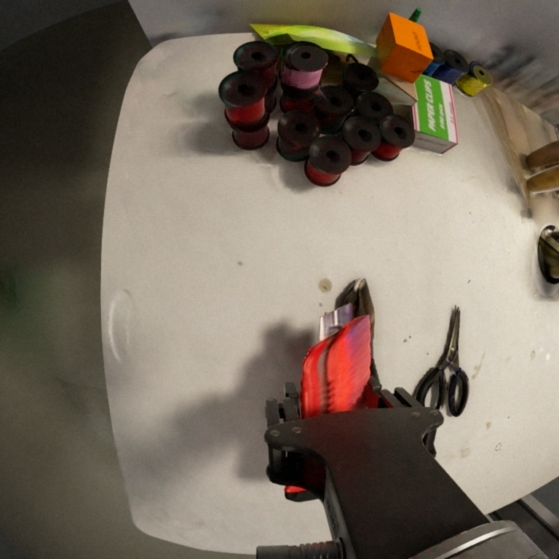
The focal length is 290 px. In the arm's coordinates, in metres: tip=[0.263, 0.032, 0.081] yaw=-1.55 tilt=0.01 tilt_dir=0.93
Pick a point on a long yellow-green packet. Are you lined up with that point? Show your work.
Long yellow-green packet: pixel (275, 37)
Spot straight below the gripper: (318, 370)
Error right in the image ≈ -0.033 m
Error up in the image ≈ 0.289 m
Image right, in the arm's axes = (cos(yaw), sin(yaw)) = (cos(-1.55), sin(-1.55)) = (0.021, -1.000)
Image up, in the arm's axes = (-sin(yaw), cos(yaw)) = (1.000, 0.021)
Move = error right × image right + error up × image up = -0.033 × (0.021, -1.000) + 0.289 × (1.000, 0.021) = (0.288, 0.039) m
Target = tip + move = (0.263, 0.032) + (0.288, 0.039) = (0.551, 0.071) m
Length of the move = √(0.288² + 0.039²) = 0.291 m
Lined up (within 0.02 m)? 0.291 ≥ 0.02, so no
